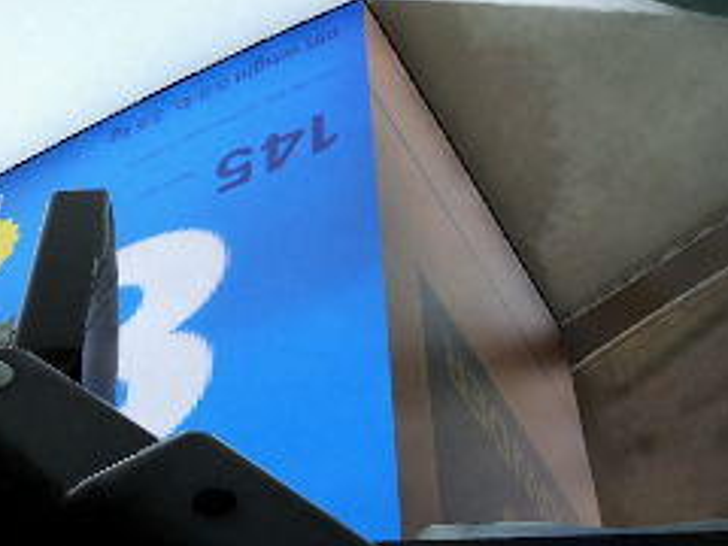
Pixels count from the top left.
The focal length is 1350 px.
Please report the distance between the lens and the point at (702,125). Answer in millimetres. It's 453 millimeters away.
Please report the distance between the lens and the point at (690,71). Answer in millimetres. It's 439 millimeters away.
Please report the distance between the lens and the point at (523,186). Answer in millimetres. It's 465 millimeters away.
